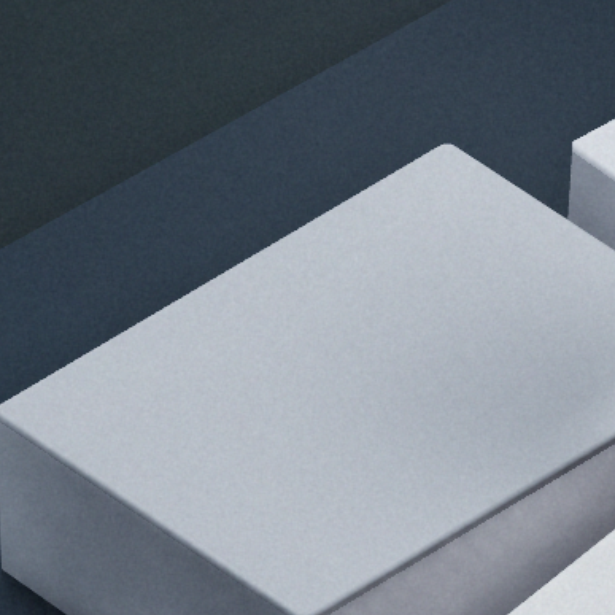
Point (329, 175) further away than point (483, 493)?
yes

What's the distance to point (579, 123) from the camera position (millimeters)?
589

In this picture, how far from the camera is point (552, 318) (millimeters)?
512

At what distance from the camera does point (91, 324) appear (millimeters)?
551

